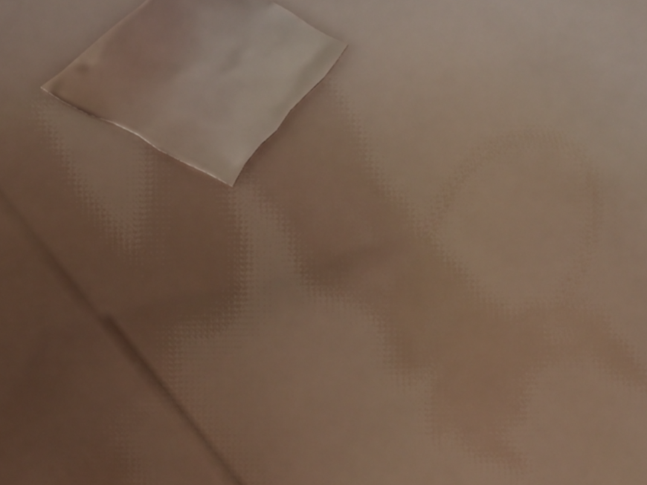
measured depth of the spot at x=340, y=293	40.5 cm
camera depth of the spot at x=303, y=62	45.1 cm
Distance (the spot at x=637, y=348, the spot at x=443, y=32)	16.2 cm
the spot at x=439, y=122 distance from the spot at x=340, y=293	9.2 cm
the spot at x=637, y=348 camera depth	40.7 cm
